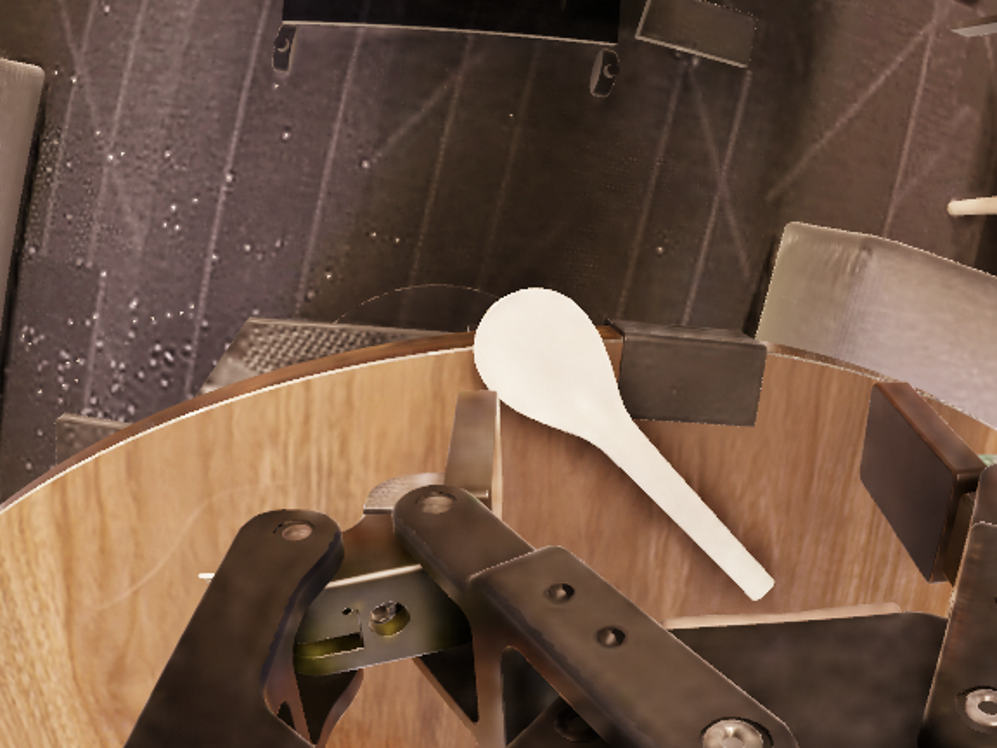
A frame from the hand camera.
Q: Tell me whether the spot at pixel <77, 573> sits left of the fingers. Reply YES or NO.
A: YES
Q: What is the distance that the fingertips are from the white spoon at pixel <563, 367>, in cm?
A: 10.9 centimeters
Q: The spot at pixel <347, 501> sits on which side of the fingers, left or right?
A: left
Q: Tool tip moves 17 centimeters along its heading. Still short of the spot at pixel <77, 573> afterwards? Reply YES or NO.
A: NO
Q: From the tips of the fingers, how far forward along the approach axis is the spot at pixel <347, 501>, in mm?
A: 89 millimeters
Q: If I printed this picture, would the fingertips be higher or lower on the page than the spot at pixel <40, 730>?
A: higher
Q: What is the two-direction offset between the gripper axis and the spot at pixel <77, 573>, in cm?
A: left 18.2 centimeters / down 9.6 centimeters
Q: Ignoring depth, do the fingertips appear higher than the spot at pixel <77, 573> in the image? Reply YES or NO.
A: YES
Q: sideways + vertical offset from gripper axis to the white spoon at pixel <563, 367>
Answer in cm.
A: left 1.8 centimeters / down 3.3 centimeters
